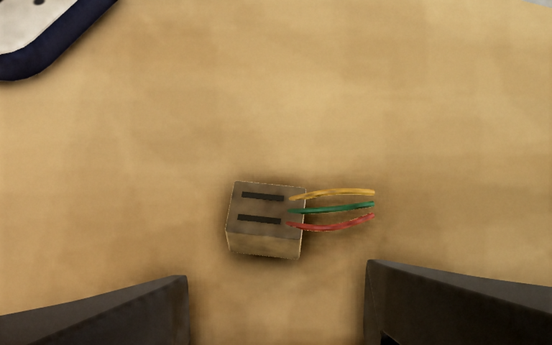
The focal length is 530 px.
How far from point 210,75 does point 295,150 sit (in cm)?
3.0

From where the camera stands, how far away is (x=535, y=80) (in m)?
0.128

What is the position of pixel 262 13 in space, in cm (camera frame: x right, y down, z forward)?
(-0.4, -4.2, 14.0)

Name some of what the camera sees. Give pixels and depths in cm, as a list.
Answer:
- small grey connector (251,213): 9.8 cm

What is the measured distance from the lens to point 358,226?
10.8 cm

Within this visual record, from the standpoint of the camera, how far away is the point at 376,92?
0.126m

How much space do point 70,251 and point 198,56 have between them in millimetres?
56

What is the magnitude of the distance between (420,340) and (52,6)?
11.6 cm

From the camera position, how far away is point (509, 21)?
5.44 inches

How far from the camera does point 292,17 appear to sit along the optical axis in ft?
0.458

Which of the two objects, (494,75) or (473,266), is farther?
(494,75)

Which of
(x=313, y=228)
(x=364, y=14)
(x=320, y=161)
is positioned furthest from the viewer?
(x=364, y=14)

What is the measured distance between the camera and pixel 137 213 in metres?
0.110

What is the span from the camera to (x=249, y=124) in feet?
0.398

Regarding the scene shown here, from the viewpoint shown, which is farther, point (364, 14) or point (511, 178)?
point (364, 14)

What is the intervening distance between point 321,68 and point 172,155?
4.2cm

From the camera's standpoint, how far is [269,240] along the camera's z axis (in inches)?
3.83

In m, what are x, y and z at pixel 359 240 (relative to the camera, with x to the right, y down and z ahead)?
(0.017, 0.014, 0.106)
